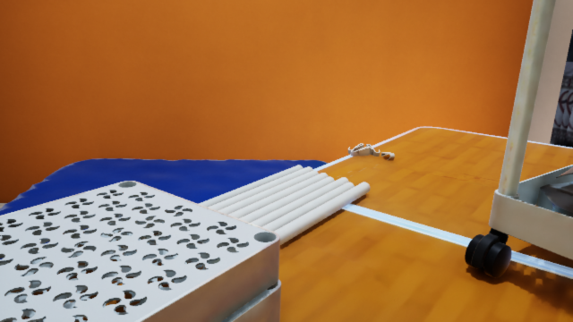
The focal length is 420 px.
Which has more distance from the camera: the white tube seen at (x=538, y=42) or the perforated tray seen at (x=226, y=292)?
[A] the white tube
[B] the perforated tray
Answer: [A]
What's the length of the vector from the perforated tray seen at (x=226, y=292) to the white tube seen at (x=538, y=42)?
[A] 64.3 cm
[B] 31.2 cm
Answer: [B]
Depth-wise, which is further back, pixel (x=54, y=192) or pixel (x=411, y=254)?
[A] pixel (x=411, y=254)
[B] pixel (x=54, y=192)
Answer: [B]
